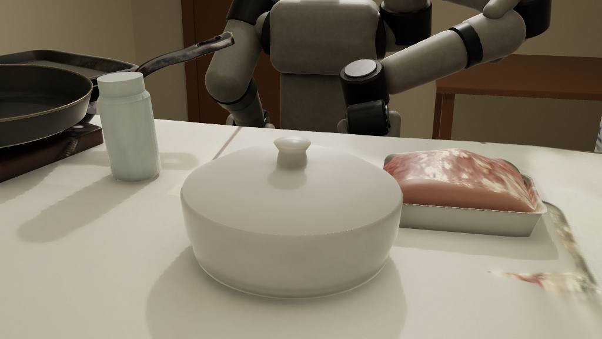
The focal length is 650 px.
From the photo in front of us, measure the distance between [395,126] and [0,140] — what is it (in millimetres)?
484

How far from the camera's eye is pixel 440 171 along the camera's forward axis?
56.5 centimetres

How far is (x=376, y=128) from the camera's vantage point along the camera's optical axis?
0.85 meters

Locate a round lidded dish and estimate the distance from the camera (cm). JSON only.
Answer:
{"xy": [304, 273], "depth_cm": 42.6}

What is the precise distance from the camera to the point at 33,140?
24.71 inches

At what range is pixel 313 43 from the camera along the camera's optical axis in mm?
1175

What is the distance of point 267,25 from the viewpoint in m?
1.20

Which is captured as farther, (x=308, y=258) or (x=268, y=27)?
(x=268, y=27)

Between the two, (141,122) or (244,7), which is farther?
(244,7)

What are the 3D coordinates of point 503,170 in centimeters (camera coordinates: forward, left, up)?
(58.0, -18.1, -0.1)

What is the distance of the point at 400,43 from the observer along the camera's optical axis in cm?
119.0

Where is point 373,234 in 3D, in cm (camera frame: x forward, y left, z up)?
(43.6, -4.9, -4.4)

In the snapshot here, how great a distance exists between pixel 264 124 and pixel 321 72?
0.998ft

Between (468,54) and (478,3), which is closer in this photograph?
(468,54)

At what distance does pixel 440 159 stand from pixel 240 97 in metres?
0.71

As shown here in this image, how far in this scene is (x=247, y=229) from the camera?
1.379 feet

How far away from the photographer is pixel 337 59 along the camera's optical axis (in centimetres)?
117.9

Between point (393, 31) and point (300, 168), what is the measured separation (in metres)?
0.77

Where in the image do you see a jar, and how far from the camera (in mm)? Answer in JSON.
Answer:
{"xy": [137, 146], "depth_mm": 612}
